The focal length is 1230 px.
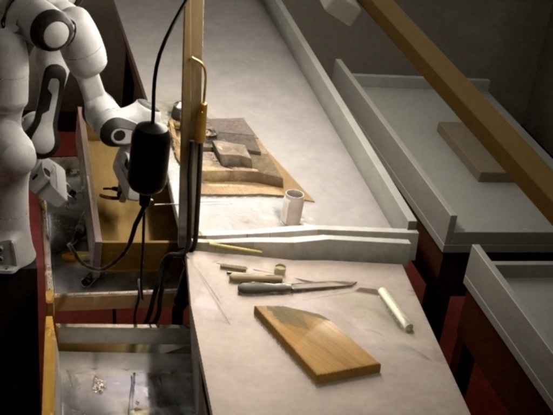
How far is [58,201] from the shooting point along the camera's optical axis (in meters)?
3.432

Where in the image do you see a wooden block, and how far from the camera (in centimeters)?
(315, 343), 274.8 centimeters

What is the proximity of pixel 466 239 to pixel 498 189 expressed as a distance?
0.404 metres

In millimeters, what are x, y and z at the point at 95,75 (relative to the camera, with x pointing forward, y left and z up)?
(3188, 467, 341)

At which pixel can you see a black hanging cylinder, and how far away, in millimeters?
(149,174), 2655 millimeters

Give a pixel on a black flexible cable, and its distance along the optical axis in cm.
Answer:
[107,266], 298.7 cm

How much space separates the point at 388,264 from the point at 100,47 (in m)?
0.920

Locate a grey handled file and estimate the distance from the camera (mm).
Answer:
(268, 287), 2941 mm

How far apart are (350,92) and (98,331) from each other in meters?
1.354

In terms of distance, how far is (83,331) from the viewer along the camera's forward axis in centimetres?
309.3

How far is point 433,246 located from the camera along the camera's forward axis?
3.391m

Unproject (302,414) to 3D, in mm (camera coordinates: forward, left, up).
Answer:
(2551, -54, -428)

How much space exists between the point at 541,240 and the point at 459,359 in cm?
41.6

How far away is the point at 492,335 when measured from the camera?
303.5 cm

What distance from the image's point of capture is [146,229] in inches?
136.07

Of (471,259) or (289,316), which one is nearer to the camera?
(289,316)

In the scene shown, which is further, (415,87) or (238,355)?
(415,87)

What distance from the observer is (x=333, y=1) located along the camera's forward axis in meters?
2.451

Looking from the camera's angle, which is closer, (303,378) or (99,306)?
(303,378)

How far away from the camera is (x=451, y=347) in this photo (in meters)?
4.664

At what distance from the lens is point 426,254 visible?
11.266 feet
